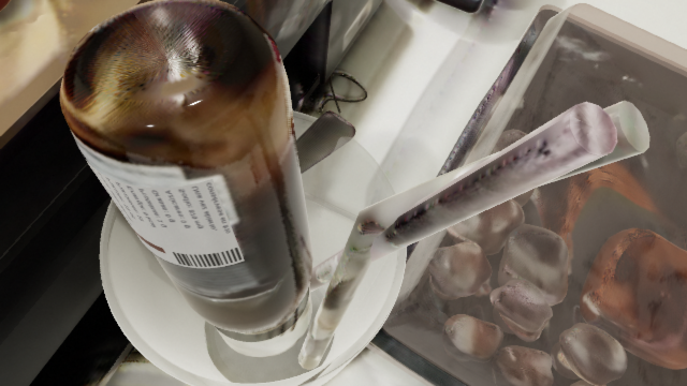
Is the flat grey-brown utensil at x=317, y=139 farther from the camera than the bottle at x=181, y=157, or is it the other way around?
the flat grey-brown utensil
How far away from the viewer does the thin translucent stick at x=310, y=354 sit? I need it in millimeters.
219 millimetres
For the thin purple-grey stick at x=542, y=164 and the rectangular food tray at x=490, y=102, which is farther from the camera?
the rectangular food tray
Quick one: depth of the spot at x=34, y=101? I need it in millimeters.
120 millimetres
